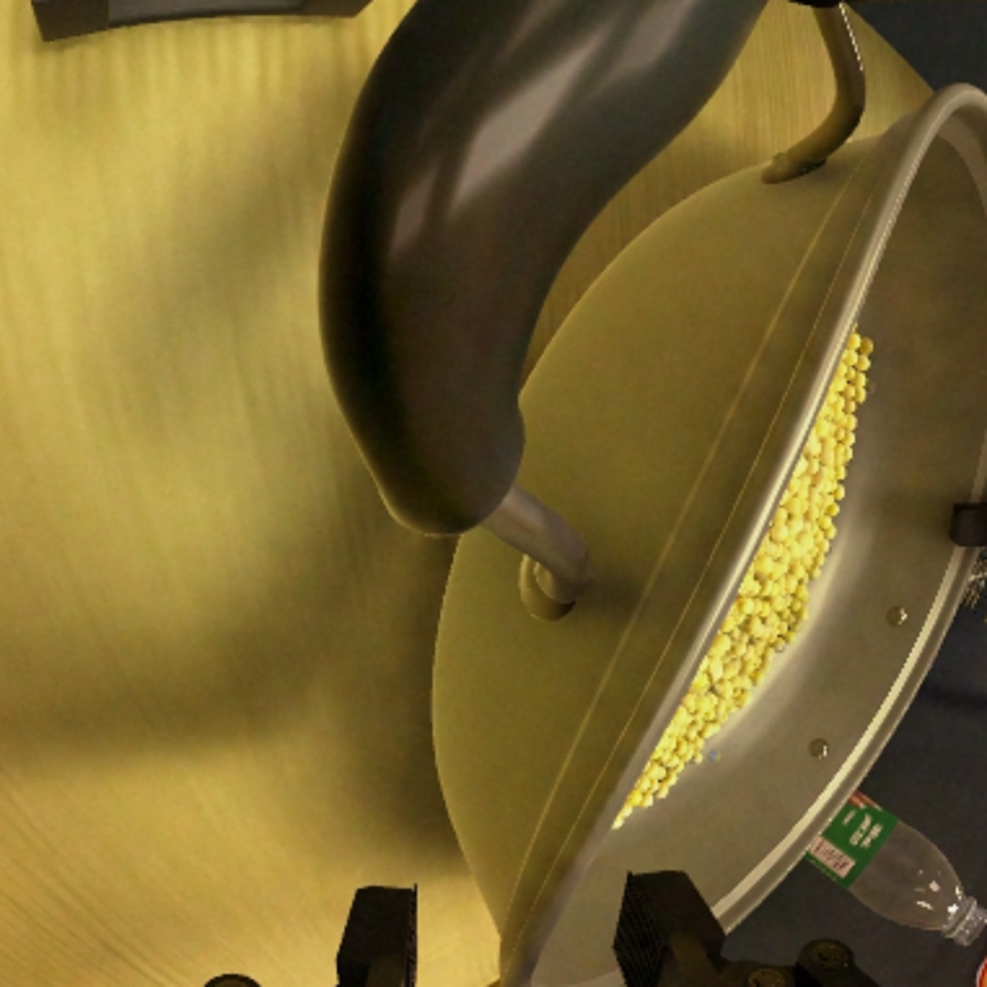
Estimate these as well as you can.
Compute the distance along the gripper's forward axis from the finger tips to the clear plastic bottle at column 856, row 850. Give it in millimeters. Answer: 205 mm
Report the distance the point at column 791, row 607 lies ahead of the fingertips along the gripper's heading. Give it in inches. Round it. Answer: 7 in
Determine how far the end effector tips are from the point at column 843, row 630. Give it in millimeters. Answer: 244 mm
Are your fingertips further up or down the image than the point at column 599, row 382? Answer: down
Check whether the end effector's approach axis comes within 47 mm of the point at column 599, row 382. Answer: no
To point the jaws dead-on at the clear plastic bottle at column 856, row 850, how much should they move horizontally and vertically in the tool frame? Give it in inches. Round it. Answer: right: 10 in, down: 7 in
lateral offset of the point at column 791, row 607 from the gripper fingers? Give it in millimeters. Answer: right: 149 mm
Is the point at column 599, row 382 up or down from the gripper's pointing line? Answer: up
